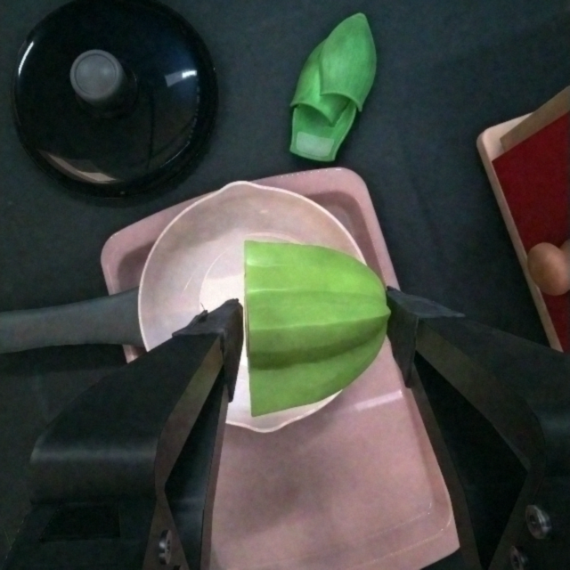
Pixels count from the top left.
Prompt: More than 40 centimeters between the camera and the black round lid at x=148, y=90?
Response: No

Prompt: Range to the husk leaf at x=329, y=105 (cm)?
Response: Approx. 25.0 centimeters

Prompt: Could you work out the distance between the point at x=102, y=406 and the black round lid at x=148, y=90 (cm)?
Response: Approx. 21.1 centimeters

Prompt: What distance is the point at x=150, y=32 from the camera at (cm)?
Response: Approx. 24.8 centimeters

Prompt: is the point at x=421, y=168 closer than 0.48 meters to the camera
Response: Yes

